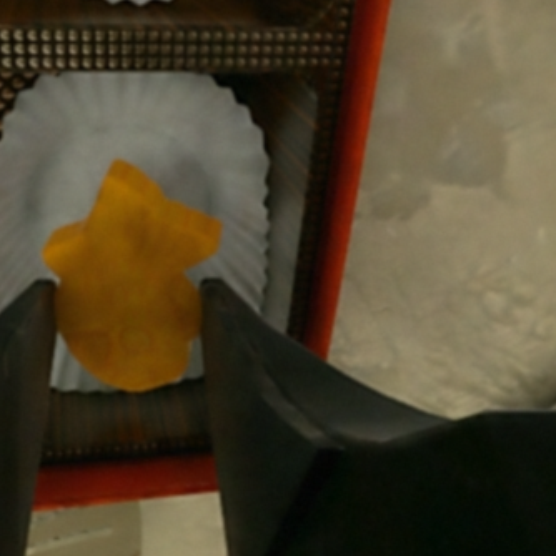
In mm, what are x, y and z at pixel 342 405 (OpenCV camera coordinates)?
(7, 15, 80)

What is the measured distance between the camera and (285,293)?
150 mm

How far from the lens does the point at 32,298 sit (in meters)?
0.12

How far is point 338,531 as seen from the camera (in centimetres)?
6.7

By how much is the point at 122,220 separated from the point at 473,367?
0.567 feet

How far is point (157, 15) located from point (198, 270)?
0.09 meters

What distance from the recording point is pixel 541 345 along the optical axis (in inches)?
10.08

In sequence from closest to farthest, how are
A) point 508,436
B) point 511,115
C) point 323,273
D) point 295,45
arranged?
1. point 508,436
2. point 295,45
3. point 323,273
4. point 511,115

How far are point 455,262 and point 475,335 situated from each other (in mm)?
36

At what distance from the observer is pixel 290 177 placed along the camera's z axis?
0.14 metres

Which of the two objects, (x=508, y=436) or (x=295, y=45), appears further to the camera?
(x=295, y=45)

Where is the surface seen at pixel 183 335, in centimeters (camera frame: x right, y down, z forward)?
(-2.3, 1.3, 14.3)

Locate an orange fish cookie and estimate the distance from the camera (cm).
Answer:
(125,302), 12.9 cm

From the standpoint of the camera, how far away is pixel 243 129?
0.15m

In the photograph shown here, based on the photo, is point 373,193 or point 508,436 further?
point 373,193

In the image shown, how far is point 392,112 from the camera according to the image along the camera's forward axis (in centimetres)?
18.3

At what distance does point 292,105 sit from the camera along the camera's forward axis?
13.4 cm

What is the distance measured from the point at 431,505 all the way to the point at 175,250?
88 millimetres
